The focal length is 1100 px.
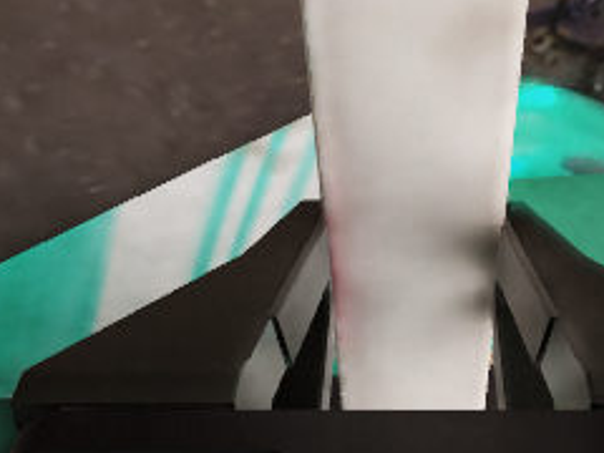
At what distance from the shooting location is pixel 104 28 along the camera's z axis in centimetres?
32.6

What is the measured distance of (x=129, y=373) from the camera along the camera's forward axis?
0.345 ft

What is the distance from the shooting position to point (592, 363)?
4.04 inches

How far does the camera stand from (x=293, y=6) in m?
0.33

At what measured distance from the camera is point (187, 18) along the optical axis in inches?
12.85

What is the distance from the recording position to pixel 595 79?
1.179ft

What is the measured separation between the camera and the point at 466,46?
5.02 inches
